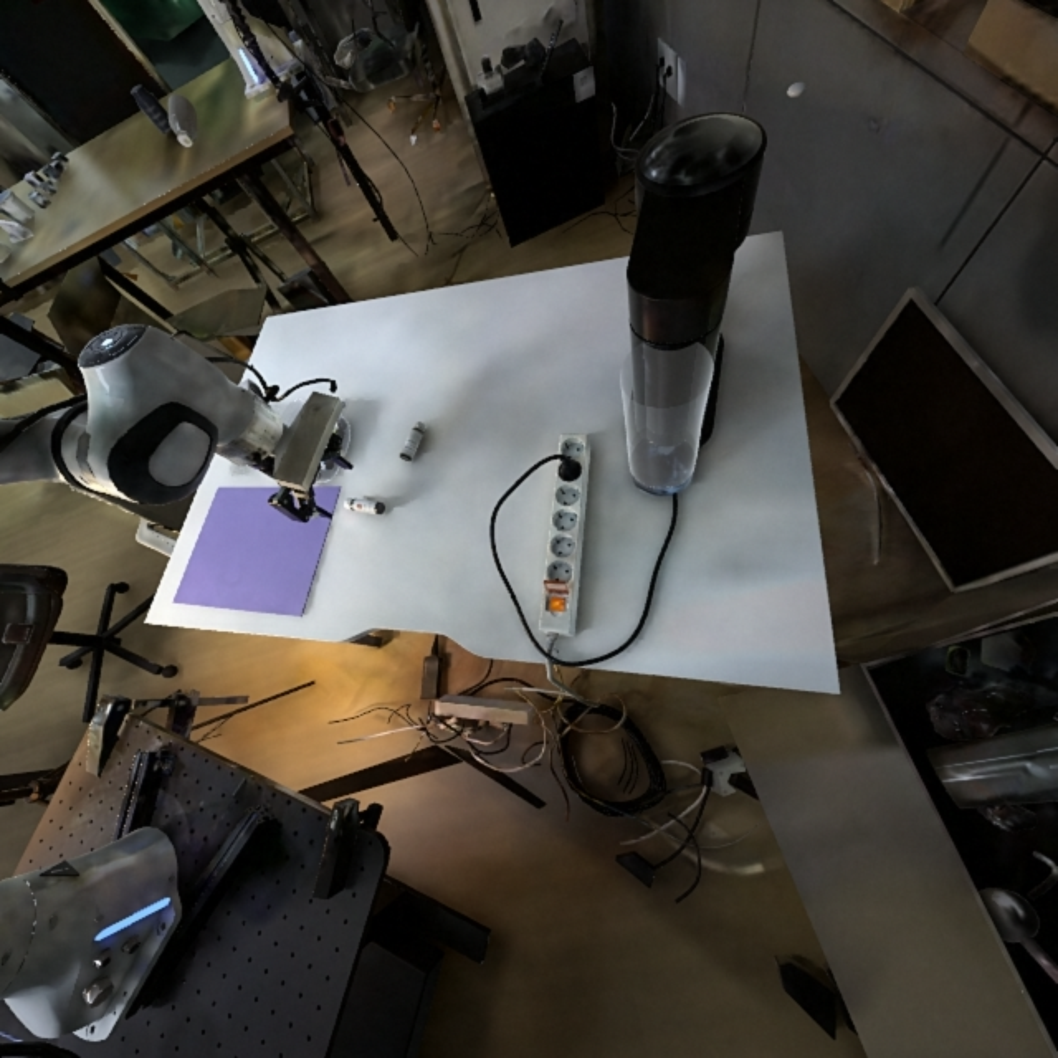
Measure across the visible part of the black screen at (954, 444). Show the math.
Physical size ≈ 61.6 cm
Endpoints: (878, 331), (1037, 568)
Size in pixels = sqrt((1037 - 878)^2 + (568 - 331)^2) = 285 px
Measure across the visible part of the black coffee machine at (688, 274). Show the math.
Physical size ≈ 10.6 cm
Endpoints: (628, 264), (728, 282)
Size in pixels = sqrt((728 - 628)^2 + (282 - 264)^2) = 102 px
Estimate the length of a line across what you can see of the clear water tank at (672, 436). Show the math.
Physical size ≈ 9.1 cm
Endpoints: (626, 440), (700, 434)
Size in pixels = sqrt((700 - 626)^2 + (440 - 434)^2) = 74 px
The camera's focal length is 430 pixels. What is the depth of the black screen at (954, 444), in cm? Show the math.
Depth = focal length * physical size / size in pixels = 430 * 61.6 / 285 = 92.9 cm
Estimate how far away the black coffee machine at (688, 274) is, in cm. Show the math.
Depth = focal length * physical size / size in pixels = 430 * 10.6 / 102 = 44.7 cm
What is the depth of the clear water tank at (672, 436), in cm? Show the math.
Depth = focal length * physical size / size in pixels = 430 * 9.1 / 74 = 52.9 cm
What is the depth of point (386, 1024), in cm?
102.3
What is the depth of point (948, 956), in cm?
59.0
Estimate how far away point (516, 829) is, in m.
1.22
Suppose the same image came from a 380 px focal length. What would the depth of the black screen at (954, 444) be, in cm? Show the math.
Depth = focal length * physical size / size in pixels = 380 * 61.6 / 285 = 82.1 cm
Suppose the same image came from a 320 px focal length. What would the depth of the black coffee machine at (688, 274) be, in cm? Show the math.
Depth = focal length * physical size / size in pixels = 320 * 10.6 / 102 = 33.3 cm
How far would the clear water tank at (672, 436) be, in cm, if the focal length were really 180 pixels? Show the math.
Depth = focal length * physical size / size in pixels = 180 * 9.1 / 74 = 22.1 cm
